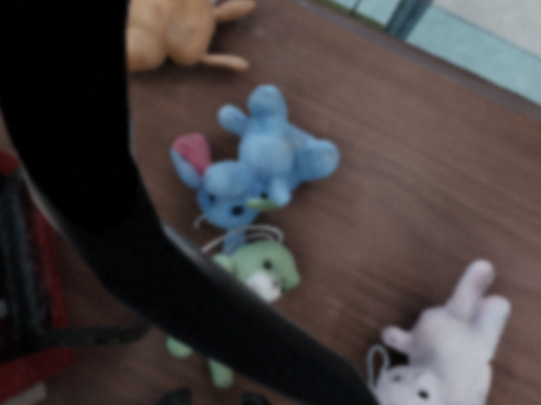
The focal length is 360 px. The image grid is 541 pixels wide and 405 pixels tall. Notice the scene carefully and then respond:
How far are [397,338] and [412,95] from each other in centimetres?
14.0

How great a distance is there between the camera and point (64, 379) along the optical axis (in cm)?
18.0

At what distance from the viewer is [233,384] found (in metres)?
0.188

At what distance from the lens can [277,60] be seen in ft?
0.751

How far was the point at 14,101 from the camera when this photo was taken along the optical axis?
1.5 centimetres

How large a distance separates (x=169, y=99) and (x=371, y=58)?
0.123m

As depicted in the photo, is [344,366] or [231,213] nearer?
[344,366]

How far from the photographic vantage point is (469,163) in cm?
22.5

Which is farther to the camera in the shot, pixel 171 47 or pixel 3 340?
pixel 171 47

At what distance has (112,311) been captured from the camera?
0.623 feet

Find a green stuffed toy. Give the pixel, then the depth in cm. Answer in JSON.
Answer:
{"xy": [259, 265], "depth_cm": 17.0}

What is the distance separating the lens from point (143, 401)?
18.2 cm

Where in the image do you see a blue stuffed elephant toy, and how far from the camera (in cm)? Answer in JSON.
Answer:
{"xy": [281, 167], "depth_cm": 18.5}

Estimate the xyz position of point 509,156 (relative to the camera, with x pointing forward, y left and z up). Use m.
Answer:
(0.228, -0.135, 0.024)

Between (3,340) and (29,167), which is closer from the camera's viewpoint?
(29,167)

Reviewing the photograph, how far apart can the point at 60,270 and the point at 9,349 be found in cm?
6.4

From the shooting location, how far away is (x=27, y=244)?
0.150 m

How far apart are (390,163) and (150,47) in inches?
5.90

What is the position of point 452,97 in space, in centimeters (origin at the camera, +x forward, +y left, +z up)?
(23.3, -10.4, 6.0)

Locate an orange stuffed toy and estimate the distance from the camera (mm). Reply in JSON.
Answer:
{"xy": [187, 18], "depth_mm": 203}
